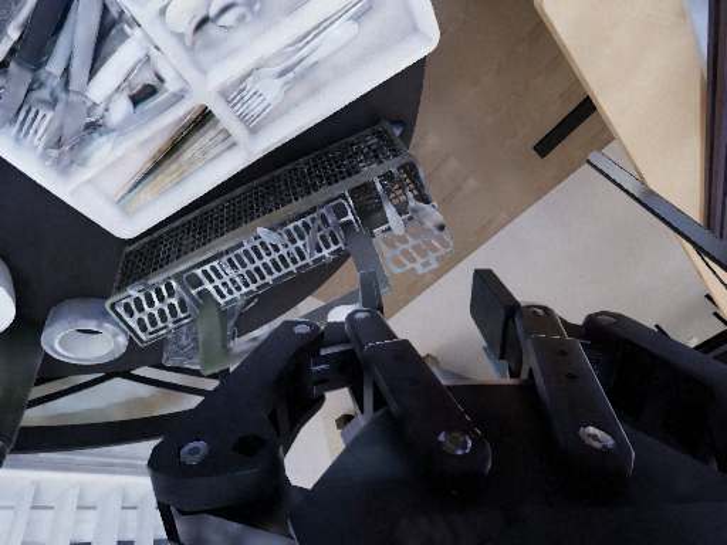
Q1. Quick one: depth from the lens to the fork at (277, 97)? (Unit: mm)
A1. 525

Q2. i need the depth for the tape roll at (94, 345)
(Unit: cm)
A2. 71.4

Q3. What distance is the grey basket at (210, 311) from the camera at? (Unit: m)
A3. 0.548

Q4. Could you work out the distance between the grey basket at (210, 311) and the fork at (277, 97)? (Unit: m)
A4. 0.299

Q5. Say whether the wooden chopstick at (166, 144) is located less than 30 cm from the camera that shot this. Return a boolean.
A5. False

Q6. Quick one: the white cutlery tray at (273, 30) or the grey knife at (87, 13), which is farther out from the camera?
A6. white cutlery tray

